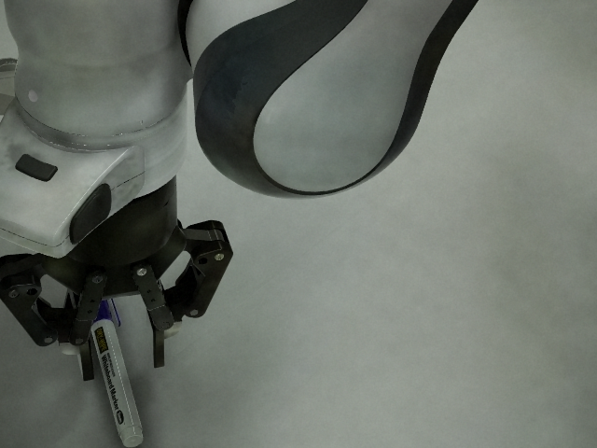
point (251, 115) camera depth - 535 millimetres
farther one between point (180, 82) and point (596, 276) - Point (596, 276)
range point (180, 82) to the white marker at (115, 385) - 241 millimetres
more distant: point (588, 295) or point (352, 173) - Point (588, 295)
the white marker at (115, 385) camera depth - 801 millimetres
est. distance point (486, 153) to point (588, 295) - 156 millimetres
